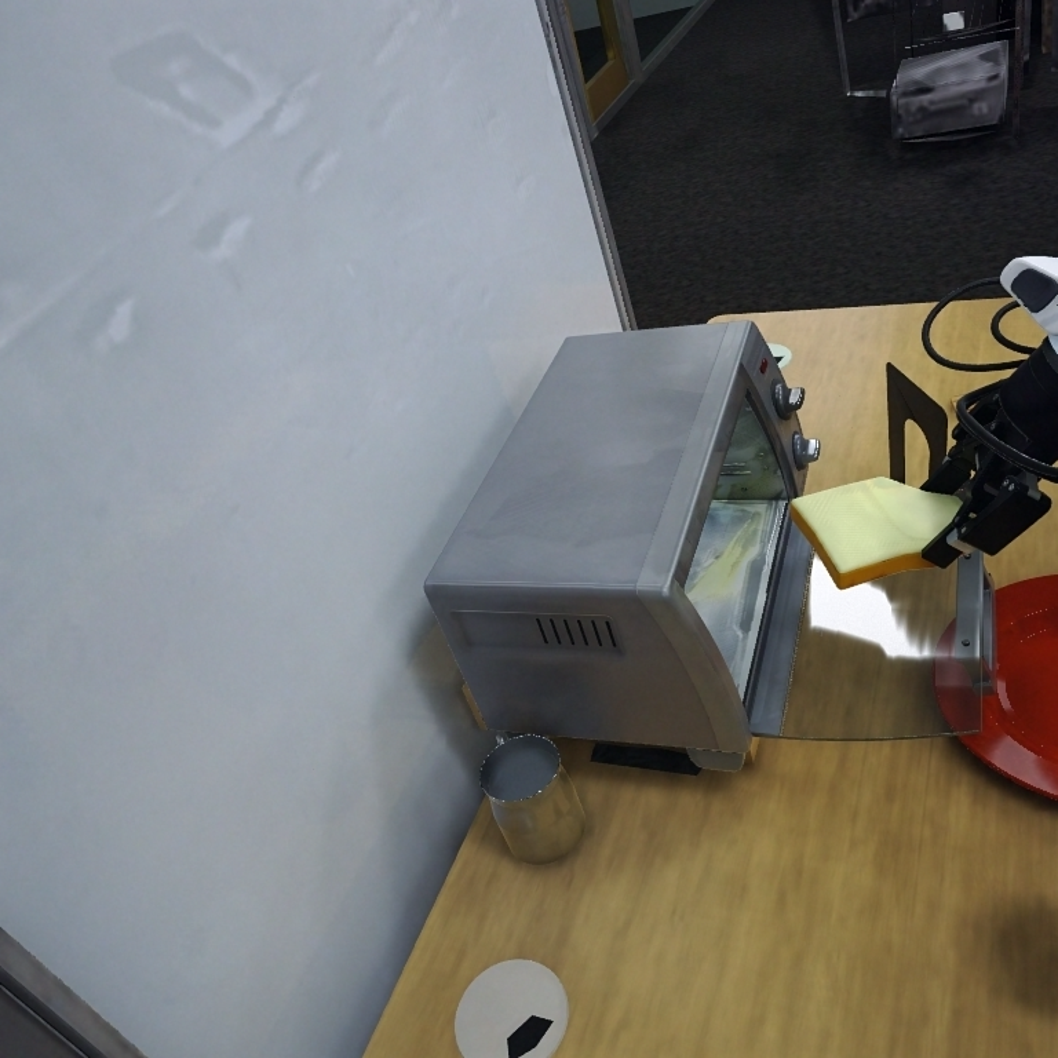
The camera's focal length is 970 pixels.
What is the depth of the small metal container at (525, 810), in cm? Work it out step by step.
Real size ≈ 10.6 cm
Edge pixels: (508, 740), (558, 859)
Size in pixels = sqrt((558 - 508)^2 + (859 - 740)^2) = 129 px
Distance from the camera = focal length * real size / size in pixels = 970 * 10.6 / 129 = 79.7 cm
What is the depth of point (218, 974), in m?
0.659
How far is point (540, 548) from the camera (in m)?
0.751
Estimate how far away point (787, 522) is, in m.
0.936
